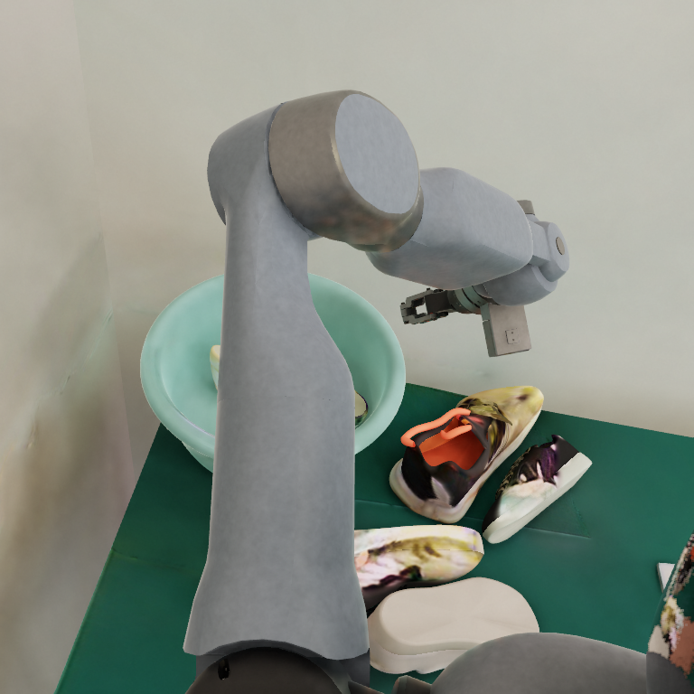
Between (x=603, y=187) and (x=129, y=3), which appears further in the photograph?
(x=603, y=187)

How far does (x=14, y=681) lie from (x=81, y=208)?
81.1cm

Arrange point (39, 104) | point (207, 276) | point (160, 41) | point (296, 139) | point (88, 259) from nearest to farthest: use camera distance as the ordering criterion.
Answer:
1. point (296, 139)
2. point (39, 104)
3. point (160, 41)
4. point (88, 259)
5. point (207, 276)

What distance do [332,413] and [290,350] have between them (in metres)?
0.045

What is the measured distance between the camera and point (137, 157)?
49.13 inches

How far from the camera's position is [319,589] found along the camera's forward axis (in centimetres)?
43.5

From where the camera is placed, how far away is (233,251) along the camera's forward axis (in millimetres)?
490

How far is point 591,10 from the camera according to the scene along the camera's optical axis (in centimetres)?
99.6

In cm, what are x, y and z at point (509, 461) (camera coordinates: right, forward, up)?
(25.1, 121.2, -17.7)

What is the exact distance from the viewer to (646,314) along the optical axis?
1.329 metres

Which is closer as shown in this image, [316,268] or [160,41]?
[160,41]

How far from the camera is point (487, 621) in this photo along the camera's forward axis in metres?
0.957

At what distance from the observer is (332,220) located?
1.639ft

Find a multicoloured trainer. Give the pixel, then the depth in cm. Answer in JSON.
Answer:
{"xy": [452, 476], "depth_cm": 107.7}

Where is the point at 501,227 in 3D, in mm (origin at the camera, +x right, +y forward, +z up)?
(135, 680, 104)

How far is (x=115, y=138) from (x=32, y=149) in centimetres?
20.6

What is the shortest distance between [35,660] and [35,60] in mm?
1043

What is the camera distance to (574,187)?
117.8cm
